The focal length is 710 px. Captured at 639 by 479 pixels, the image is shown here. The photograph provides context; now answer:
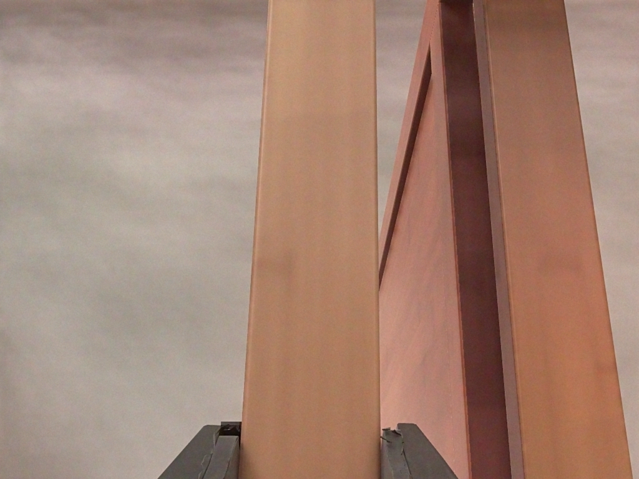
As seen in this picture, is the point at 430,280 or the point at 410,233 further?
the point at 410,233

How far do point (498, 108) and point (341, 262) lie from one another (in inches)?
2.59

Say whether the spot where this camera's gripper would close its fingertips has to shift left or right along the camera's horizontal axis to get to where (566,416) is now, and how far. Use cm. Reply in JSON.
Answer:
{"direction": "right", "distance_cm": 4.5}

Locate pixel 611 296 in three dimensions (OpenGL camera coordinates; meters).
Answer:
(0.205, -0.040, -0.497)

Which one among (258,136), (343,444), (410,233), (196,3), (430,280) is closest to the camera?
(343,444)

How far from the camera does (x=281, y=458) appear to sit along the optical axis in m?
0.093

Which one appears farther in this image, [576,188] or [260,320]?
[576,188]

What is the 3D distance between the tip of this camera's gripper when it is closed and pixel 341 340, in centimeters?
1.7

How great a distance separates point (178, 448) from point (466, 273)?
342mm

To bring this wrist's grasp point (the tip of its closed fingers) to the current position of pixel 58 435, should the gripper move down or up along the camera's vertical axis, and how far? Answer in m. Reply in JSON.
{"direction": "down", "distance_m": 0.097}

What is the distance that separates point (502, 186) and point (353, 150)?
1.77 inches

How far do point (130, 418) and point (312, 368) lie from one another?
1.311 ft

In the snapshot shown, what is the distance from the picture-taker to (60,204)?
52.5cm

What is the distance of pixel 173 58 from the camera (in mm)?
577

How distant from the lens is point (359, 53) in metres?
0.118

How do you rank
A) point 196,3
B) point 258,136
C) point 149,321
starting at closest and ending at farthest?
point 149,321 → point 258,136 → point 196,3

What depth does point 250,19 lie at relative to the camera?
1.945ft

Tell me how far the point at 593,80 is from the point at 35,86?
1.471 ft

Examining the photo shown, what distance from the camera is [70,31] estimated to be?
58.8 centimetres

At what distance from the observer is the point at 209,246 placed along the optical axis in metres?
0.512

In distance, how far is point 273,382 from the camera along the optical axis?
96 mm

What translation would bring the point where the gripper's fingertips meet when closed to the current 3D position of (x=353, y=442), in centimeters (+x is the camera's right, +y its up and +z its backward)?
(0.6, 0.4, 0.5)

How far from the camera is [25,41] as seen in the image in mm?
584

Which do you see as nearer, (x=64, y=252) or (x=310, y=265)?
(x=310, y=265)

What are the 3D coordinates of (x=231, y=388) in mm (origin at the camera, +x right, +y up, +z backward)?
(-58, -100, -472)

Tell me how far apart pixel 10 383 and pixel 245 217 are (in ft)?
0.641

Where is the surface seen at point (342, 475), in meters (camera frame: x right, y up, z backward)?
(0.003, -0.031, -0.092)
